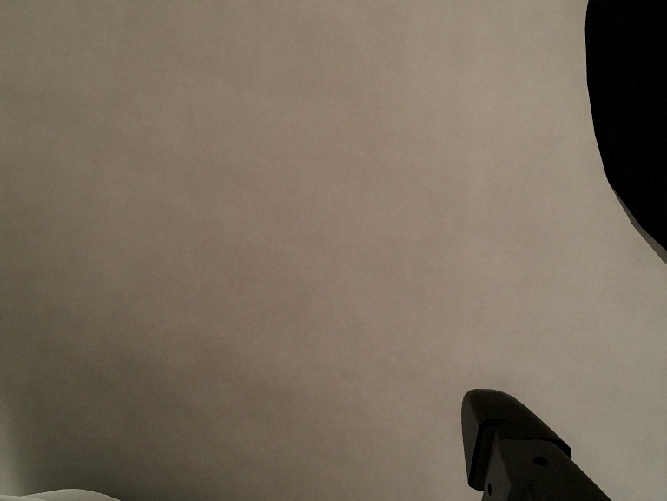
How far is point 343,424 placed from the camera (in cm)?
17.0

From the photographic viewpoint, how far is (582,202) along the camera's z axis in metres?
0.120

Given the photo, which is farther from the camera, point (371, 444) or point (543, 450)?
point (371, 444)

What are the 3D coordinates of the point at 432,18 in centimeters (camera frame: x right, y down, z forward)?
(1.7, -4.1, 12.2)

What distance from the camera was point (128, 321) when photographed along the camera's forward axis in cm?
20.3

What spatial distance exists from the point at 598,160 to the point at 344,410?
0.086 m

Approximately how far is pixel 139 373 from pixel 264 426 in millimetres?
47

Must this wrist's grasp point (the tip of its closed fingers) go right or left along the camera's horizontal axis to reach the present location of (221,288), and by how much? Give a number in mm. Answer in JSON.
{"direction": "left", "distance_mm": 32}

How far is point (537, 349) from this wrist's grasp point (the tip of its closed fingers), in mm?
52

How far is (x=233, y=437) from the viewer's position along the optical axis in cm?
19.5

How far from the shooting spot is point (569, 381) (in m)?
0.133

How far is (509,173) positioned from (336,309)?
0.173ft

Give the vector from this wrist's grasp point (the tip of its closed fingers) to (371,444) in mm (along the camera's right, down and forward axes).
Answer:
(5, 26, 71)

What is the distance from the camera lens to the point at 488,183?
128 mm

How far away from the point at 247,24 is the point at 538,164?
0.066 meters

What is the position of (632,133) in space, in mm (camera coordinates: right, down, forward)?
(7, -3, 17)

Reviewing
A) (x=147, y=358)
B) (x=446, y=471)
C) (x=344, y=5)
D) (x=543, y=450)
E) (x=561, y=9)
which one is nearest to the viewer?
(x=543, y=450)

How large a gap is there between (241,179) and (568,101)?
7.5 cm

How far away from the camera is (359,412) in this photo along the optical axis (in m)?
0.166

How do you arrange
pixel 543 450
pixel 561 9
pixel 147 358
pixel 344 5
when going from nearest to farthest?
pixel 543 450 → pixel 561 9 → pixel 344 5 → pixel 147 358

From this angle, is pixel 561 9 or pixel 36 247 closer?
pixel 561 9

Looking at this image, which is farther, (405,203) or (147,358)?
(147,358)

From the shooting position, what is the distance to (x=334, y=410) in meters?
0.170

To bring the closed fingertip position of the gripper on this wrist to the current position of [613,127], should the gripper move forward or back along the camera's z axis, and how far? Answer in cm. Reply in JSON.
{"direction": "back", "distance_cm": 7.9}

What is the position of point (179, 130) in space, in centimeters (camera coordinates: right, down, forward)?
(-3.7, -2.9, 16.5)

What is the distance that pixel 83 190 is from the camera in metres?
0.193

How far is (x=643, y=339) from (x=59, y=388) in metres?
0.191
